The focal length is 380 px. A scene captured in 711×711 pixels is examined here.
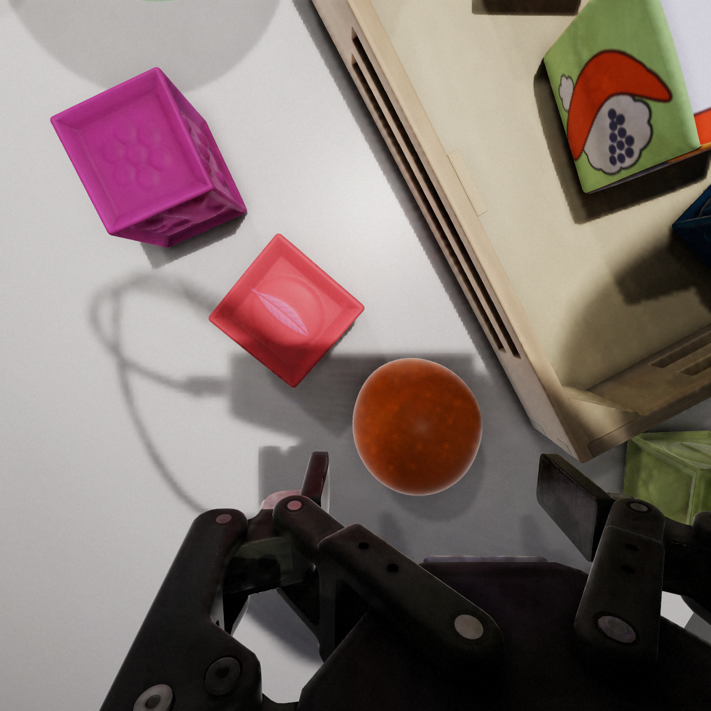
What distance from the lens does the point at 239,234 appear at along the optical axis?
22.7 centimetres

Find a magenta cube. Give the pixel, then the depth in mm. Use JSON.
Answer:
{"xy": [166, 194], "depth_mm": 174}

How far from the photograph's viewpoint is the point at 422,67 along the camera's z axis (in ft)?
0.68

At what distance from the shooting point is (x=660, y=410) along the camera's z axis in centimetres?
19.3

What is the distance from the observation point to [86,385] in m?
0.24

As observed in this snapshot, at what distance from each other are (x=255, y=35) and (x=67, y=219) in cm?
15.0

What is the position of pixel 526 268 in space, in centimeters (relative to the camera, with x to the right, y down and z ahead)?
(10.2, -5.2, 22.7)

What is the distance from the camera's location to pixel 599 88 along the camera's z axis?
0.563 ft

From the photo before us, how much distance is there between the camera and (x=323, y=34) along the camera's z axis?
0.687 feet

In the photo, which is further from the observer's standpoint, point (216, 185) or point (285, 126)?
point (285, 126)

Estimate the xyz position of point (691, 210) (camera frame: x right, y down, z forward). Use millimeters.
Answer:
(193, -83, 219)

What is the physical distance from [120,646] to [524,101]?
0.44 m

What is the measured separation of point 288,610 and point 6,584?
0.644 feet

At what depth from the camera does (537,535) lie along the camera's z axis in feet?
0.87

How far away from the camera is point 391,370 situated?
197 mm

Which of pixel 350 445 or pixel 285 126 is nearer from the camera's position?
pixel 285 126

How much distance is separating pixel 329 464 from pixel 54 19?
297mm

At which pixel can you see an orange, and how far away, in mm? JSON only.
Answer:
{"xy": [440, 428], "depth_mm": 177}

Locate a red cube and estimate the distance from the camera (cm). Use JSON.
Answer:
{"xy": [273, 295], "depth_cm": 18.2}

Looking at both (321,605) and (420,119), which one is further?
(420,119)
